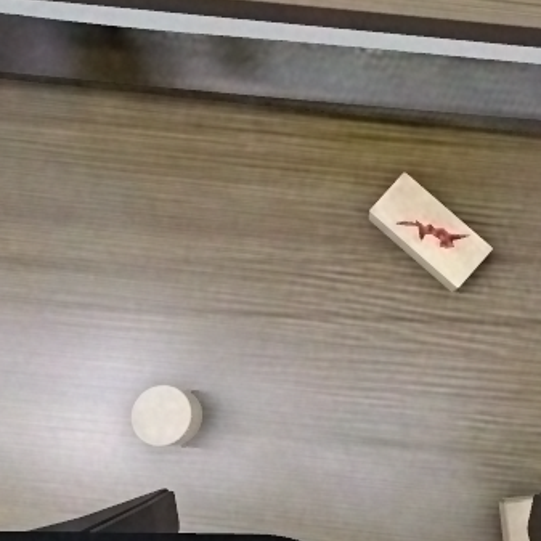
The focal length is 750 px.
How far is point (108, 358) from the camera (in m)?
0.40
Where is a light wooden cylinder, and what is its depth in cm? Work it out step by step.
Position in the image: (164, 424)
Edges: (131, 415), (201, 415)
Apparent size = 201 - 131 = 70 px
Actual size ≈ 3.5 cm
Distance from the camera = focal length * actual size / apparent size = 750 * 3.5 / 70 = 37.5 cm
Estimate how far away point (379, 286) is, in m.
0.41
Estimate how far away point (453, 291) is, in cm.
40.1
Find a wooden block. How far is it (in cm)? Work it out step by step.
Position in the image: (414, 222)
Edges: (385, 194), (473, 271)
Apparent size = sqrt((473 - 385)^2 + (271 - 194)^2) = 117 px
Actual size ≈ 6.2 cm
Distance from the camera = focal length * actual size / apparent size = 750 * 6.2 / 117 = 39.7 cm
